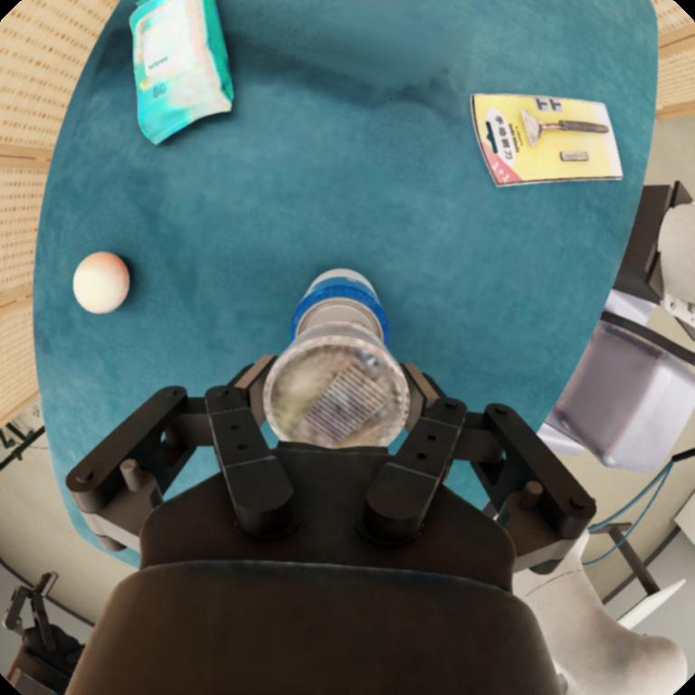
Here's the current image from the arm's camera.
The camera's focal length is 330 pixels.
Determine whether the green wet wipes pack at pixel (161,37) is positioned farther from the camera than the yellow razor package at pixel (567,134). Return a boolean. False
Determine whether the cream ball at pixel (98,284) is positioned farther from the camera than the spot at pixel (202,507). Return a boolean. True
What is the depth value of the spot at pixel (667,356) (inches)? Around 12.7 in.
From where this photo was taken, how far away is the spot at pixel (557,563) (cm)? Around 6.3 cm.
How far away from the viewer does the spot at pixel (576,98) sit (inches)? Around 9.0 in.
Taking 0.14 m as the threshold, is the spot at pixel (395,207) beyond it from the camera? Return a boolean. True
